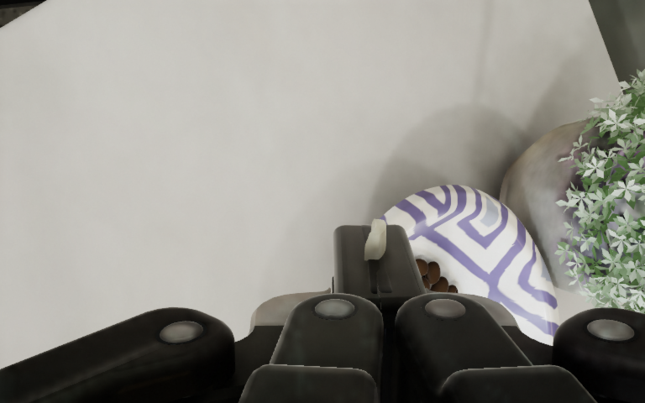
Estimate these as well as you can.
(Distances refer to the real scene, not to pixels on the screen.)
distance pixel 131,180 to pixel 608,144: 20.7 centimeters
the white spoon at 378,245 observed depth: 11.0 centimeters
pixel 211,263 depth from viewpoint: 25.3 centimeters
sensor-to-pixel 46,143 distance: 21.6 centimeters
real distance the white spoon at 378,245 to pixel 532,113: 29.8 centimeters
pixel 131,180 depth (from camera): 23.3 centimeters
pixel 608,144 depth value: 31.4 centimeters
